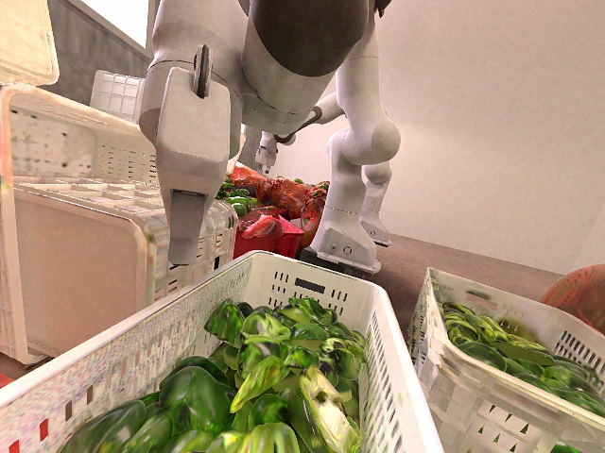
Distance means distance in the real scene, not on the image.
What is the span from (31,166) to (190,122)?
806 millimetres

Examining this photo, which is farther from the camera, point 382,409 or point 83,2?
point 83,2

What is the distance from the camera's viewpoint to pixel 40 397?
6.93 inches

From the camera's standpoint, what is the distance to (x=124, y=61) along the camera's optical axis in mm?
1364

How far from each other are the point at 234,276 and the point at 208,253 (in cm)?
9.6

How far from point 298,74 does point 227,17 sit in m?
0.100

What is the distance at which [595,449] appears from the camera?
0.749 feet

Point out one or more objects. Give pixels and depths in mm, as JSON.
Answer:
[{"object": "cut green pepper", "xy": [315, 398], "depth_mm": 270}, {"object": "small red bag", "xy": [253, 231], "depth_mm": 742}]

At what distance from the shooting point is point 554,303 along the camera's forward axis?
0.705m

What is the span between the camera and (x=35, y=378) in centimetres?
17.6

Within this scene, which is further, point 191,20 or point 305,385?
point 305,385

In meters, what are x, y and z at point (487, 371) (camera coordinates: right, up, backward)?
(0.230, -0.181, -0.262)

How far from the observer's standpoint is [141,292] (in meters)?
0.353

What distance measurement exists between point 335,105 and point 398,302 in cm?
104.1

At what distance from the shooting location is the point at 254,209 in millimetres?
1182

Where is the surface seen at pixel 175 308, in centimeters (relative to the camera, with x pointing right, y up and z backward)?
(-18.9, -12.2, -31.3)

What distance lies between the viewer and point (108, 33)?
1247 mm

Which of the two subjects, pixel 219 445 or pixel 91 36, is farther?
pixel 91 36
